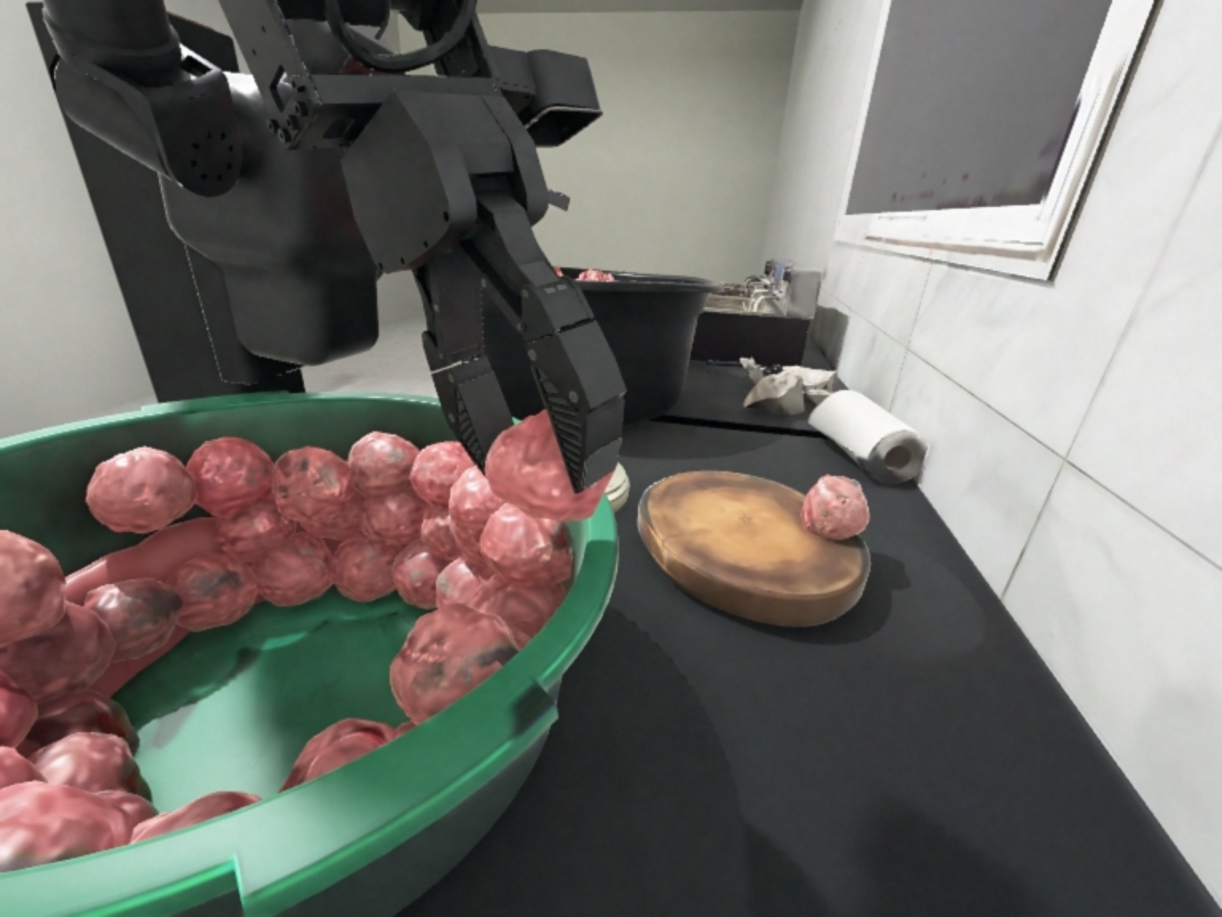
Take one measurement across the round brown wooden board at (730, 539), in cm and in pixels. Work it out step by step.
True size ≈ 23.7 cm
Edges: (638, 509), (865, 584)
Size in the image = √((865 - 638)² + (584 - 509)²) = 239 px
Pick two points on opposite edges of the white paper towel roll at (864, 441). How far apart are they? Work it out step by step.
True size ≈ 8.5 cm
Edges: (851, 457), (889, 413)
Size in the image = √((889 - 851)² + (457 - 413)²) = 58 px
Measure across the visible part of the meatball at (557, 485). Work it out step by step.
True size ≈ 6.3 cm
Edges: (499, 435), (591, 514)
Size in the image = √((591 - 499)² + (514 - 435)²) = 121 px
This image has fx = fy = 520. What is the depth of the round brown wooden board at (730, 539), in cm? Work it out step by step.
Distance = focal length × true size / size in the image = 520 × 23.7 / 239 = 51.6 cm
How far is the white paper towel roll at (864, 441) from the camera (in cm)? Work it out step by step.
Distance = focal length × true size / size in the image = 520 × 8.5 / 58 = 76.2 cm
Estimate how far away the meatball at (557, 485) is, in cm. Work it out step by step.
Distance = focal length × true size / size in the image = 520 × 6.3 / 121 = 27.1 cm
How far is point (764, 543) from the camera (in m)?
0.54
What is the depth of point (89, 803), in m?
0.23
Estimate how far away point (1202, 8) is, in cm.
38.0
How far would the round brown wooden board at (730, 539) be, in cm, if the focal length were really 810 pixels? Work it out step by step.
Distance = focal length × true size / size in the image = 810 × 23.7 / 239 = 80.3 cm
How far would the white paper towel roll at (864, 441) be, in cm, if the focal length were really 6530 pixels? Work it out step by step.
Distance = focal length × true size / size in the image = 6530 × 8.5 / 58 = 957.0 cm
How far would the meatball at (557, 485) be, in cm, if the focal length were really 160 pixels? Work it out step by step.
Distance = focal length × true size / size in the image = 160 × 6.3 / 121 = 8.3 cm
